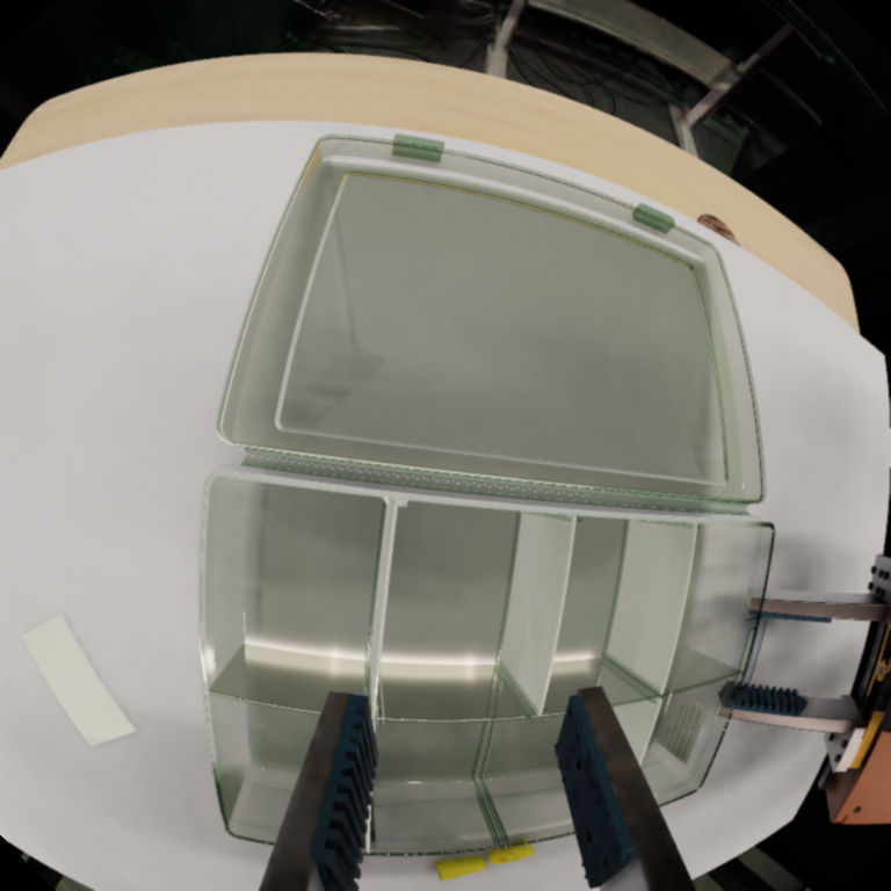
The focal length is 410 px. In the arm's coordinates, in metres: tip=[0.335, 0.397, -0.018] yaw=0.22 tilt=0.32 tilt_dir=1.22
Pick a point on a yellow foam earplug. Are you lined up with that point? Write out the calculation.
Yellow foam earplug: pixel (449, 873)
Where the gripper would land: (430, 638)
Error right in the image ≈ 0.006 m
Error up in the image ≈ -0.141 m
Image right, in the arm's axes = (cos(yaw), sin(yaw)) = (cos(0.22), sin(0.22)) = (0.976, 0.218)
Image up, in the arm's axes = (-sin(yaw), cos(yaw)) = (-0.218, 0.976)
Move = error right × image right + error up × image up = 0.006 × (0.976, 0.218) + (-0.141) × (-0.218, 0.976) = (0.037, -0.136) m
New position = tip + move = (0.335, 0.397) + (0.037, -0.136) = (0.372, 0.261) m
Length of the move = √(0.037² + (-0.136)²) = 0.141 m
Lined up (within 0.02 m)? 0.141 ≥ 0.02, so no
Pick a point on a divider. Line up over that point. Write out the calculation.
Divider: pixel (527, 665)
Where the gripper would land: (430, 638)
Error right in the image ≈ 0.027 m
Error up in the image ≈ -0.001 m
Image right, in the arm's axes = (cos(yaw), sin(yaw)) = (cos(0.22), sin(0.22)) = (0.976, 0.218)
Image up, in the arm's axes = (-sin(yaw), cos(yaw)) = (-0.218, 0.976)
Move = error right × image right + error up × image up = 0.027 × (0.976, 0.218) + (-0.001) × (-0.218, 0.976) = (0.027, 0.005) m
New position = tip + move = (0.335, 0.397) + (0.027, 0.005) = (0.362, 0.402) m
Length of the move = √(0.027² + 0.005²) = 0.027 m
Lined up before the move (within 0.02 m)? 0.027 ≥ 0.02, so no
